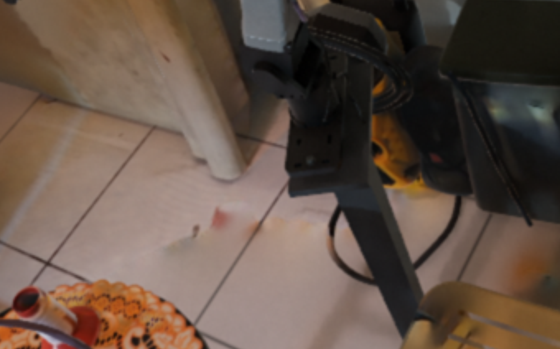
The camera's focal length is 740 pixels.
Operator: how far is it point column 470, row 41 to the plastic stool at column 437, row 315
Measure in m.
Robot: about 0.51 m
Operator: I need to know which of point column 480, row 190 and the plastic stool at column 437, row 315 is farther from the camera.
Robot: point column 480, row 190
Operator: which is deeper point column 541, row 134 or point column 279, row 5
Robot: point column 541, row 134
